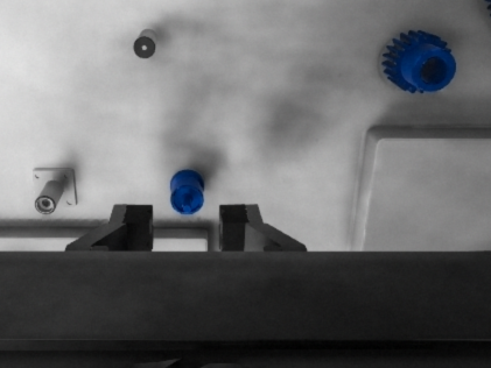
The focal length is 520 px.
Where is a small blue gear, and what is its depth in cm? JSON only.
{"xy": [404, 64], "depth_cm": 18.8}
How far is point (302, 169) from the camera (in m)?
0.219
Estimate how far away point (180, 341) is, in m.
0.115
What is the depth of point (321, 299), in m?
0.127
